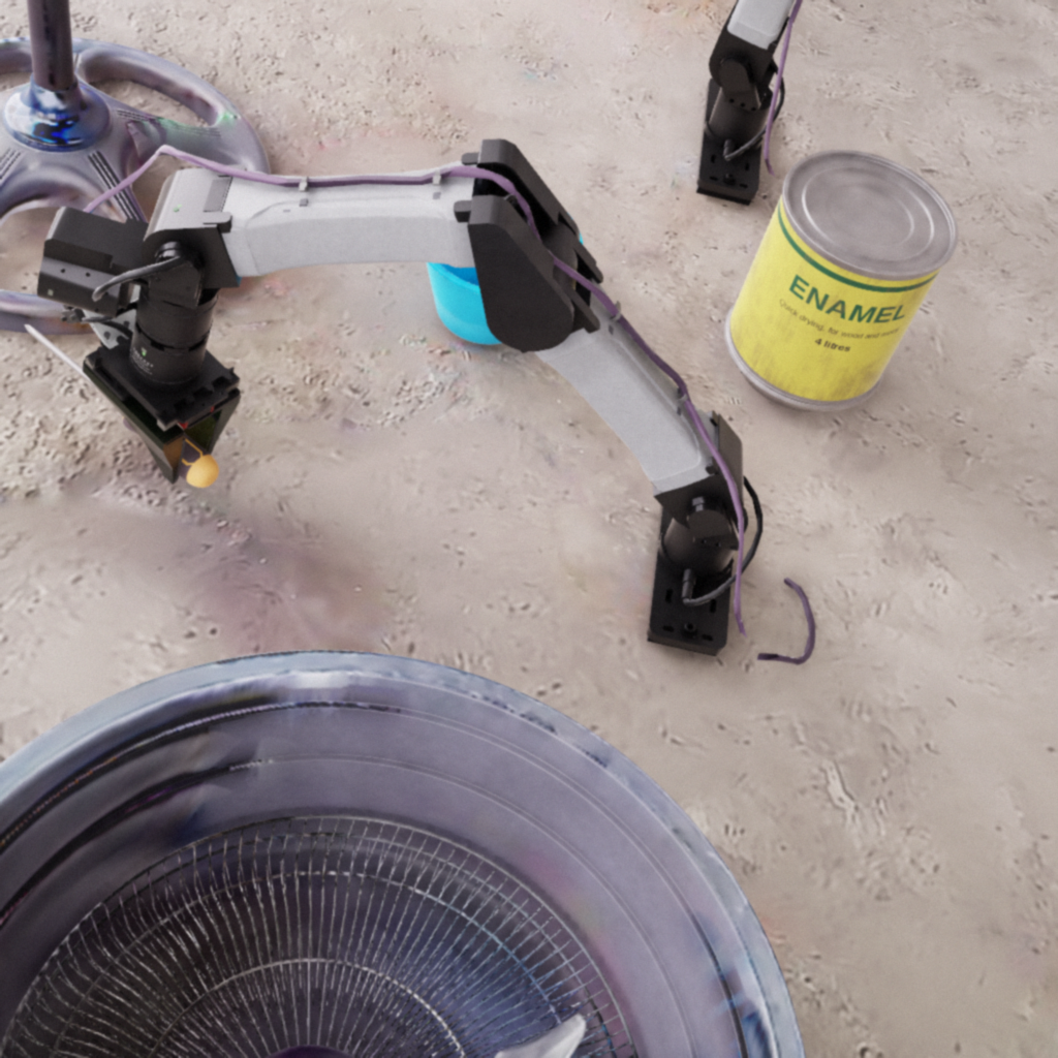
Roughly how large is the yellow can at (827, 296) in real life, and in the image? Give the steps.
Actual size ≈ 25.8 cm
Edge pixels: (775, 402), (895, 162)
Size in pixels = √((895 - 775)² + (402 - 162)²) = 268 px
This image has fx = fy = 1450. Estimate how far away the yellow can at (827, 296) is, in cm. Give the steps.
Distance = focal length · actual size / size in pixels = 1450 · 25.8 / 268 = 139.6 cm
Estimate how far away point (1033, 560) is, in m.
1.425
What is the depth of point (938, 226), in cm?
136.8
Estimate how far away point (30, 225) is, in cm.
143.8
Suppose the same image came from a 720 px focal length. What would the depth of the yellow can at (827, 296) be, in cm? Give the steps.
Distance = focal length · actual size / size in pixels = 720 · 25.8 / 268 = 69.3 cm
